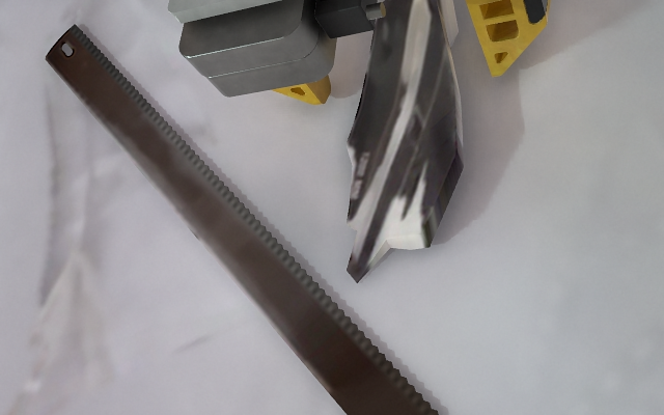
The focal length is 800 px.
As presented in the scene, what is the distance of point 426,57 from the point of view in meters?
0.323

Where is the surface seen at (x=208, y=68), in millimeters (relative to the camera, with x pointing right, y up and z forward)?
(-37, 41, 239)

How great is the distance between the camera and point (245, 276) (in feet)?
1.114

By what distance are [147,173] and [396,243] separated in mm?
136

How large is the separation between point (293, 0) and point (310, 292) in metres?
0.134

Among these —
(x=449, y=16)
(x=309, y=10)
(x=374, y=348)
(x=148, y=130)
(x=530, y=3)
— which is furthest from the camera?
(x=148, y=130)

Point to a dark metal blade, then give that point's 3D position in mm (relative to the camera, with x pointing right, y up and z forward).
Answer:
[241, 232], at (-39, -11, 348)

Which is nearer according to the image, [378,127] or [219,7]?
[219,7]

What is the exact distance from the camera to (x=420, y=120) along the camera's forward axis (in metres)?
0.321

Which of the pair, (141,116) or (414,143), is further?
(141,116)

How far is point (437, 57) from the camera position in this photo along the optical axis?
320 millimetres

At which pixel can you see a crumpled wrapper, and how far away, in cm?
[386, 147], 32.6 cm

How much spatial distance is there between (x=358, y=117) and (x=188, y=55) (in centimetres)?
11.4

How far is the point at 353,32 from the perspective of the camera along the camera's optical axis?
23.3cm

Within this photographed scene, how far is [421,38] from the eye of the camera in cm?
32.4

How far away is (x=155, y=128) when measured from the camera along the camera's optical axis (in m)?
0.390

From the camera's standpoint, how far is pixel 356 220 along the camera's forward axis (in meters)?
0.327

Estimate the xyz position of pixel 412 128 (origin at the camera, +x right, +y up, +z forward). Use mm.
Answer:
(32, 32, 323)

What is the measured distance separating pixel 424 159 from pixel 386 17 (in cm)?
6.4
